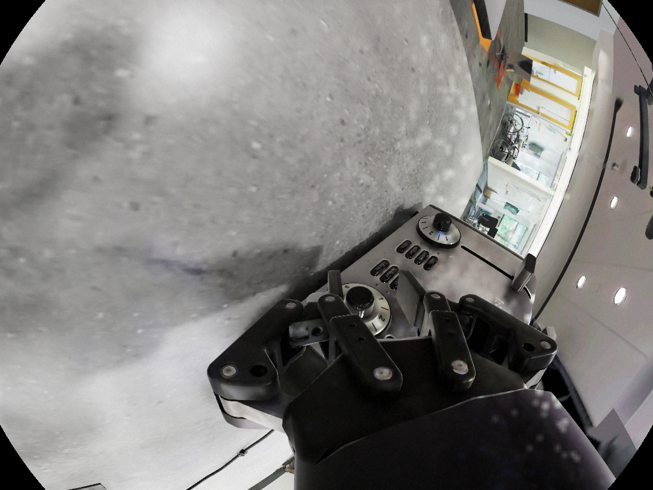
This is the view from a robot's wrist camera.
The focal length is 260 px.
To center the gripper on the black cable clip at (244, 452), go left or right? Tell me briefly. Left, judging by the image.
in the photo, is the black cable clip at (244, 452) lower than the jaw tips Yes.
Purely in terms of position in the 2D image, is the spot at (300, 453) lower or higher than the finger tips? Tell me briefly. The spot at (300, 453) is lower in the 2D image.
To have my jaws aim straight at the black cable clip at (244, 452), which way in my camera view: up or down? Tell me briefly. Direction: down.
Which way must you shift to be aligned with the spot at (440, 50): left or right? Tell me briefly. Confirmed: right.
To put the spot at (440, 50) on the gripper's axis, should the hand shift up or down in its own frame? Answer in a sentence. Go up.
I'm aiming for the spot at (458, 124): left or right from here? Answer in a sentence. For the spot at (458, 124), it's right.
